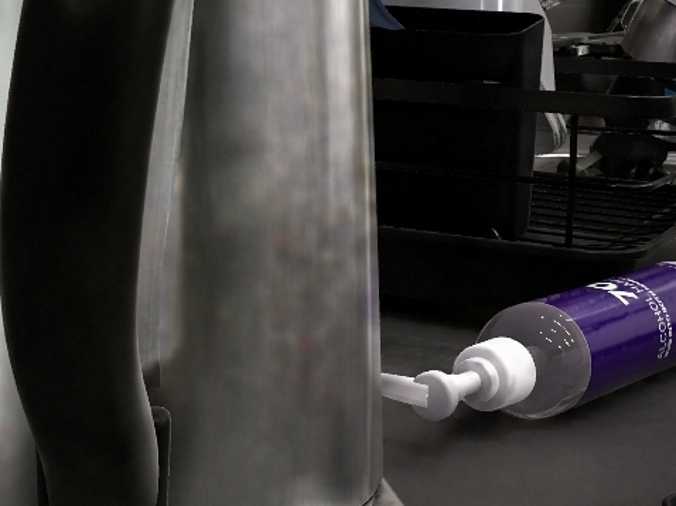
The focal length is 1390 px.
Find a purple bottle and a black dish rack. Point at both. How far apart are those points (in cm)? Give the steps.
Purple bottle: at (666, 303), depth ≈ 60.9 cm
Black dish rack: at (555, 98), depth ≈ 65.1 cm
Difference across the image ≈ 10.3 cm
Depth difference = 65.1 − 60.9 = 4.2 cm
Distance = √(difference across the image² + depth difference²) = √(10.3² + 4.2²) = 11.1 cm
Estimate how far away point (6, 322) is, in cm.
29.8
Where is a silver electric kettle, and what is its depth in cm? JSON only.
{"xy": [122, 403], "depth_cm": 30.8}
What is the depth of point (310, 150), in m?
0.368
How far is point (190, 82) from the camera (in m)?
0.349
